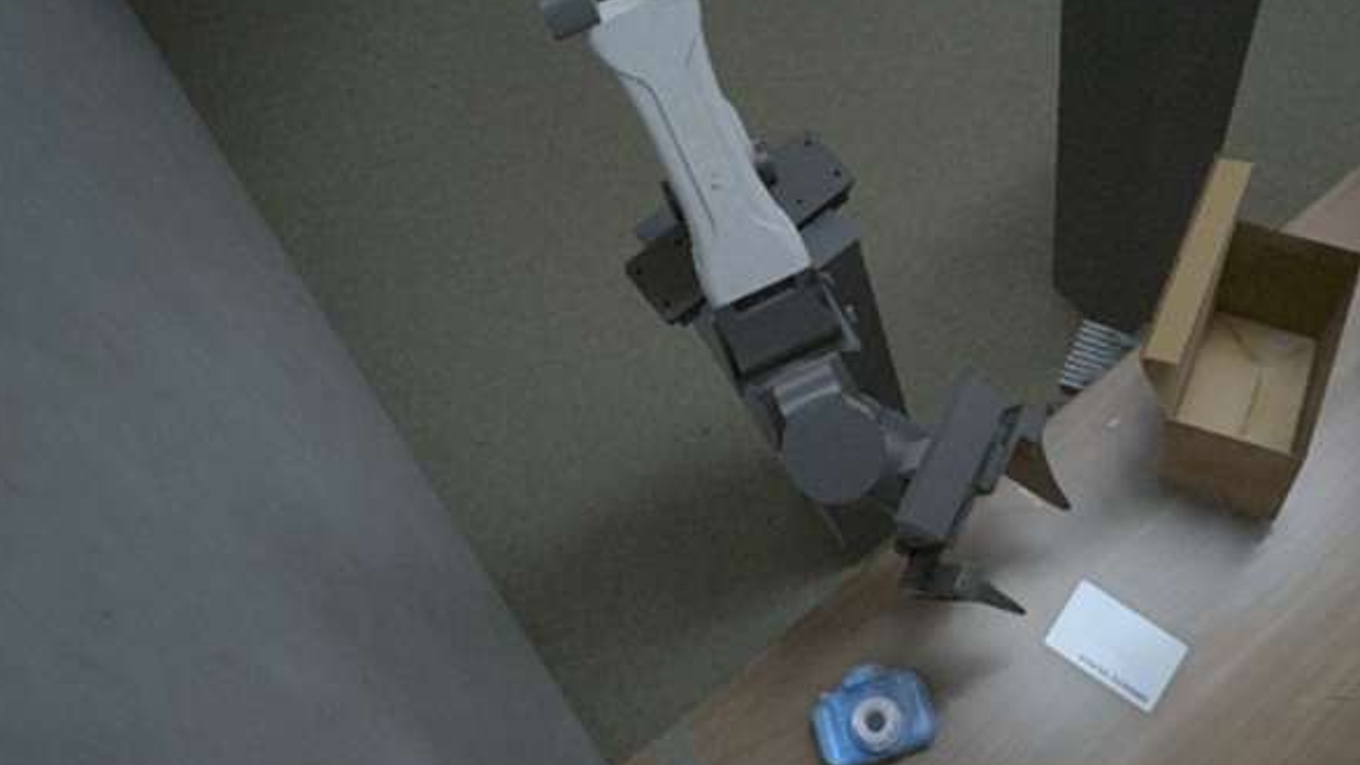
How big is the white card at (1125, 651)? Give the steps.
Physical size ≈ 8.6 cm
Edges: (1062, 609), (1168, 680)
Apparent size = √((1168 - 1062)² + (680 - 609)²) = 128 px
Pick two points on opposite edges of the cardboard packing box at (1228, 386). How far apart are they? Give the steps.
Physical size ≈ 19.9 cm
Edges: (1193, 494), (1280, 232)
Apparent size = √((1280 - 1193)² + (494 - 232)²) = 276 px
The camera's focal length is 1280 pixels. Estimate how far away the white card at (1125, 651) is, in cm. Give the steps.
Depth = focal length × physical size / apparent size = 1280 × 8.6 / 128 = 86.0 cm
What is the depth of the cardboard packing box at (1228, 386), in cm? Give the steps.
Depth = focal length × physical size / apparent size = 1280 × 19.9 / 276 = 92.3 cm
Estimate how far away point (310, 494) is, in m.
1.402
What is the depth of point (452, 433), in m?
2.004
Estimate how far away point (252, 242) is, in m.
2.006
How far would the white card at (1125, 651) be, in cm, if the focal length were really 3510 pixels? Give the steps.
Depth = focal length × physical size / apparent size = 3510 × 8.6 / 128 = 235.8 cm
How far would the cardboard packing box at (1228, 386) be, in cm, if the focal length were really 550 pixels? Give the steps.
Depth = focal length × physical size / apparent size = 550 × 19.9 / 276 = 39.7 cm
